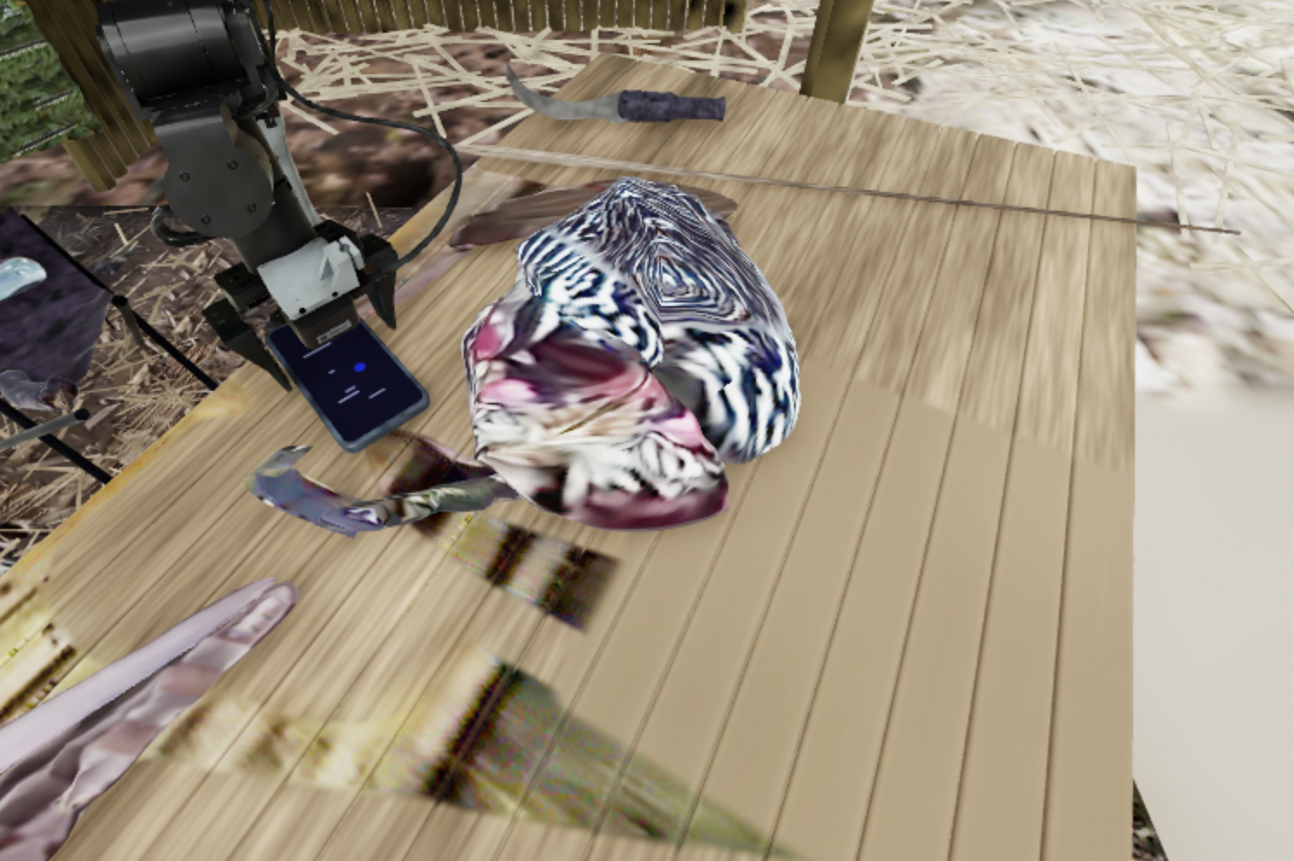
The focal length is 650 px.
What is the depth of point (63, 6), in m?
1.64
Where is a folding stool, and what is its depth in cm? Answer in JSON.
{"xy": [42, 351], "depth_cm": 94.4}
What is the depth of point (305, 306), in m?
0.44
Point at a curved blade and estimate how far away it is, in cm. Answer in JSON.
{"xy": [679, 108], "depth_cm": 81.3}
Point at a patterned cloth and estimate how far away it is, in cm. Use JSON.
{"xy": [668, 256], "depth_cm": 45.5}
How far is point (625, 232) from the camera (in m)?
0.49
